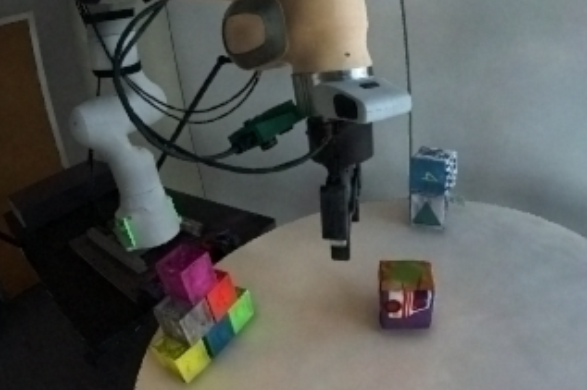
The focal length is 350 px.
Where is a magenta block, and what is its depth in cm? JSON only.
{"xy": [193, 281], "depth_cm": 43.3}
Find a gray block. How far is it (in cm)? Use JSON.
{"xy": [180, 316], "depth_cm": 42.3}
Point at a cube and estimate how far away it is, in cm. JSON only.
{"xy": [432, 207], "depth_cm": 67.4}
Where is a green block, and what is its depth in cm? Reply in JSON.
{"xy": [239, 316], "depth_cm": 52.6}
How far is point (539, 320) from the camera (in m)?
0.41
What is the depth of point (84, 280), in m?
0.81
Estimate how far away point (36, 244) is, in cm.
101.3
